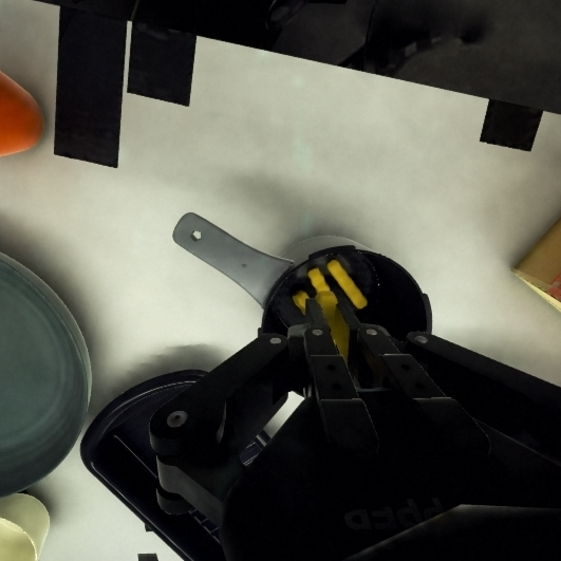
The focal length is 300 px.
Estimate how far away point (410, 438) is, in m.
0.076
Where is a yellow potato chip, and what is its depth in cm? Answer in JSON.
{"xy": [353, 293], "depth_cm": 26.1}
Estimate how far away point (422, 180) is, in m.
0.260
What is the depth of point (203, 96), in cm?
23.7
